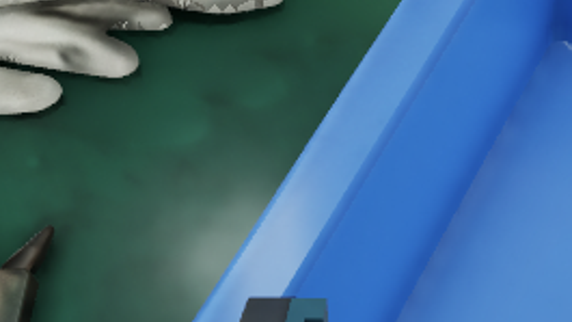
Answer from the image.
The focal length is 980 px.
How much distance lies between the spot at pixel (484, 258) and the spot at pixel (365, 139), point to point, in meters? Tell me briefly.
Estimated: 0.079 metres.
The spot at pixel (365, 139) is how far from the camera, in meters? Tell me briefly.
Estimated at 0.214 metres.
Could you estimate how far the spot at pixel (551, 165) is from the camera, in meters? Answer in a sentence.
That's 0.288 metres.
